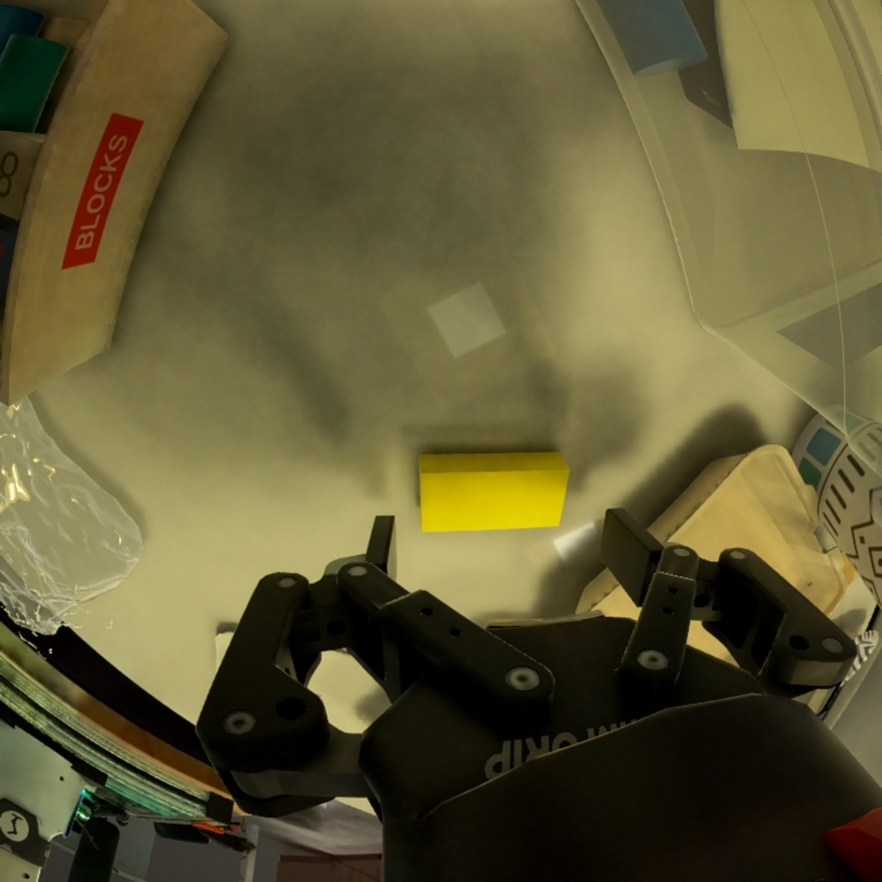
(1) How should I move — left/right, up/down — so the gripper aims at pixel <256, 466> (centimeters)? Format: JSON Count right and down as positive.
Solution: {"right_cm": -10.1, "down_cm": -2.0}
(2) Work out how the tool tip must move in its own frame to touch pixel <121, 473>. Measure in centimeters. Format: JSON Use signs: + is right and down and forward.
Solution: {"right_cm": -17.7, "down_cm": -1.6, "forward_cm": 1.8}
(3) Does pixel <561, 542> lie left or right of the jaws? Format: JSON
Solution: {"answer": "right"}
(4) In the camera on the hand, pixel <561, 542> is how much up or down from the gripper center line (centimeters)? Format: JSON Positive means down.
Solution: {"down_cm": 2.5}
